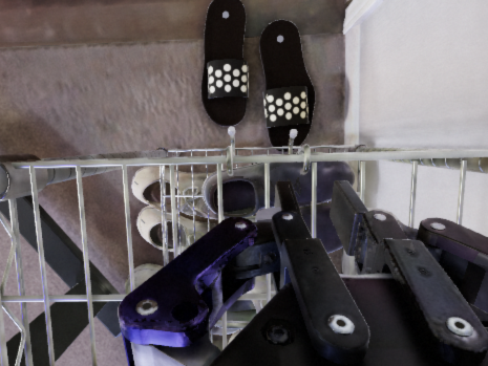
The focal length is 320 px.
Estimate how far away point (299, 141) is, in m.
0.750
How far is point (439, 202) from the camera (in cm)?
42.5
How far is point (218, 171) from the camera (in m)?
0.202
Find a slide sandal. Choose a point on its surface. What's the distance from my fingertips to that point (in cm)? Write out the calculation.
Where the fingertips would meet: pixel (309, 200), depth ~ 16.9 cm
Slide sandal: pixel (285, 71), depth ~ 73.2 cm
Ahead = object depth - fingertip depth = 73.2 - 16.9 = 56.3 cm
Right of the fingertips ~ 7.7 cm
Down from the fingertips ~ -27.3 cm
Distance = sqrt(ahead**2 + right**2 + down**2) = sqrt(56.3**2 + 7.7**2 + (-27.3)**2) = 63.0 cm
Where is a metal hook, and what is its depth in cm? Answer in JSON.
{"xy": [229, 150], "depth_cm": 19.8}
